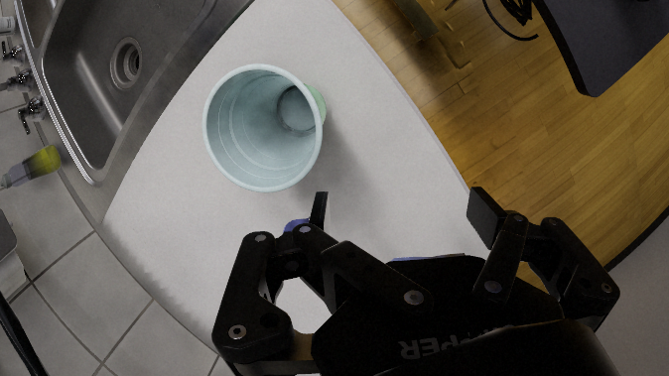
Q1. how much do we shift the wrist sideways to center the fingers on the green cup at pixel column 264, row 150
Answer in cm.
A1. left: 10.7 cm

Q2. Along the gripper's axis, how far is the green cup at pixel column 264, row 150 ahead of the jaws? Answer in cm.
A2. approx. 8.2 cm

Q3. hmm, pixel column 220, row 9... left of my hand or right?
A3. left

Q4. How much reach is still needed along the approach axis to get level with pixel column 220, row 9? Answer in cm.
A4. approx. 15.1 cm

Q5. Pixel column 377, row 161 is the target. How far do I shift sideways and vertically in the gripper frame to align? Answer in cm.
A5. right: 0.2 cm; down: 2.3 cm

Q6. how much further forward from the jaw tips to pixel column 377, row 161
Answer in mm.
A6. approx. 133 mm

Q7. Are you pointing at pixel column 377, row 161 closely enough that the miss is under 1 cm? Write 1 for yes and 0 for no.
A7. 0

